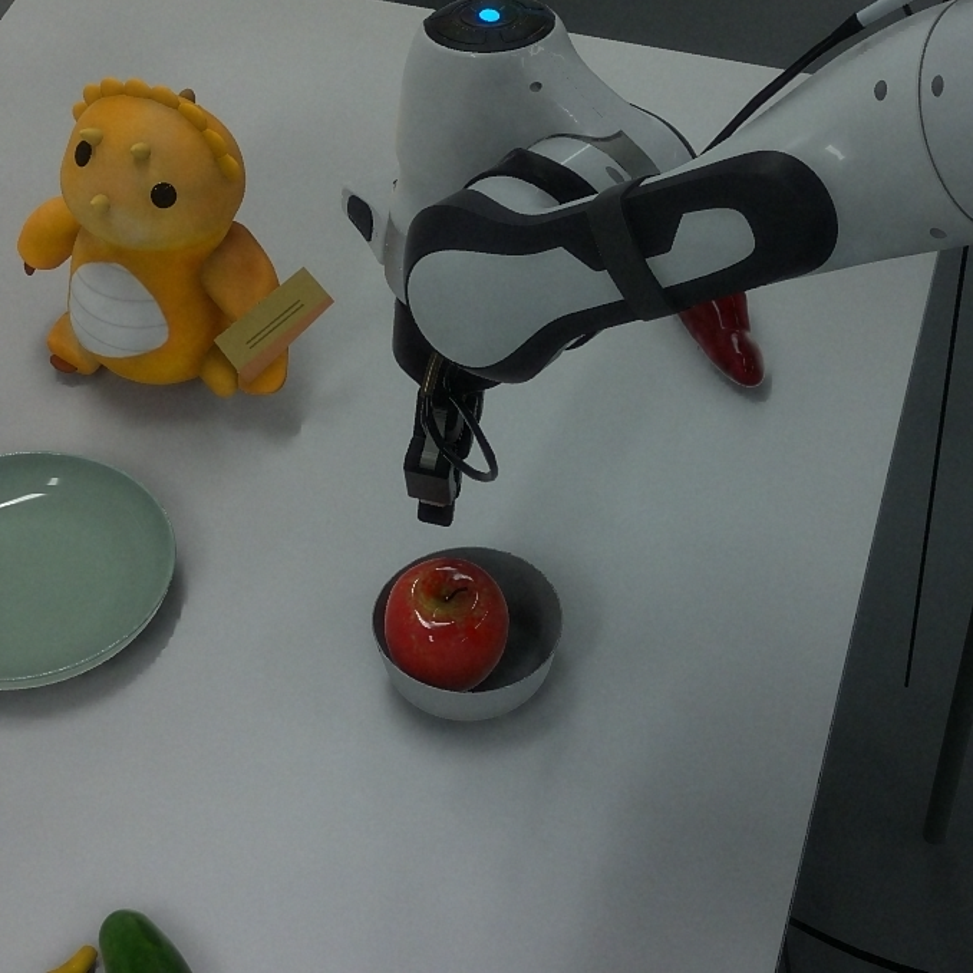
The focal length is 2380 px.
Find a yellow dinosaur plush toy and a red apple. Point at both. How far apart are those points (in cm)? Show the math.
Yellow dinosaur plush toy: pixel (167, 160), depth ≈ 152.8 cm
Red apple: pixel (435, 643), depth ≈ 144.3 cm
Offset in the image plane ≈ 35.1 cm
Depth offset = 152.8 - 144.3 = 8.5 cm
Straight-line distance = √(offset in the image plane² + depth offset²) = √(35.1² + 8.5²) = 36.1 cm
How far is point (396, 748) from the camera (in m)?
1.469
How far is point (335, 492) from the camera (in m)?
1.619
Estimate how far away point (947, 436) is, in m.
2.727
